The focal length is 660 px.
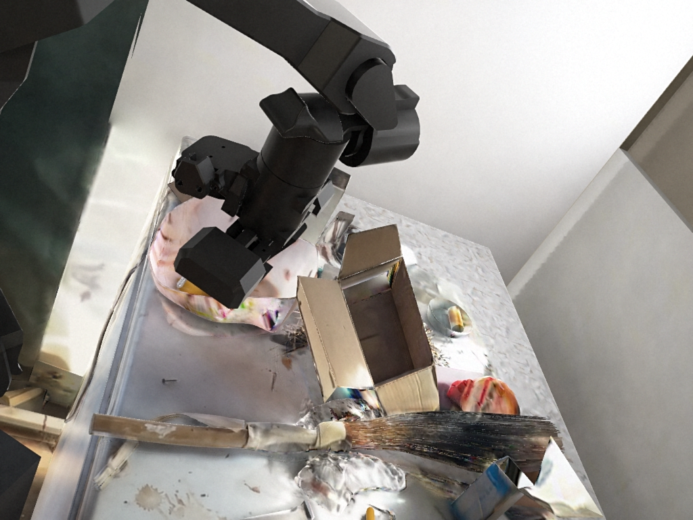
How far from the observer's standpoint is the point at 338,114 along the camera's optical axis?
508mm

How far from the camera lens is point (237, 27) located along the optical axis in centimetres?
37.2

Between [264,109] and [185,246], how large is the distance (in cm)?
12.2

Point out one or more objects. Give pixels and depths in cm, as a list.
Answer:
- brush (493, 431): 70.6 cm
- empty cardboard box (348, 336): 70.4 cm

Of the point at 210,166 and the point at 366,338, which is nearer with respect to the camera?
the point at 210,166

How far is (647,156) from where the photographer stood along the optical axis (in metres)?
1.177

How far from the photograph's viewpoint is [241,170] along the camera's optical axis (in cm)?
52.3

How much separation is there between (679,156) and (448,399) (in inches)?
25.07

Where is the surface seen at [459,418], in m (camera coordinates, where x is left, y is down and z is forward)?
(-0.122, 0.170, 0.711)

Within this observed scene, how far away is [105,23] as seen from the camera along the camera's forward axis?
3.346ft

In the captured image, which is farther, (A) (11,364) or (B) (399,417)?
(B) (399,417)

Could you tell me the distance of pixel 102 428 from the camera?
1.849ft

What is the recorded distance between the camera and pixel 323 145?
0.483 m

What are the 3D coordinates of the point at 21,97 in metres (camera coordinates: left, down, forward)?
(0.534, -0.267, 1.085)

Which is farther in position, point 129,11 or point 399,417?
point 129,11

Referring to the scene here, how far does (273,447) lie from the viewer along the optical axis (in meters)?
0.632

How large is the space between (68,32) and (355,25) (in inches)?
29.67

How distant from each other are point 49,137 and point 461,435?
861mm
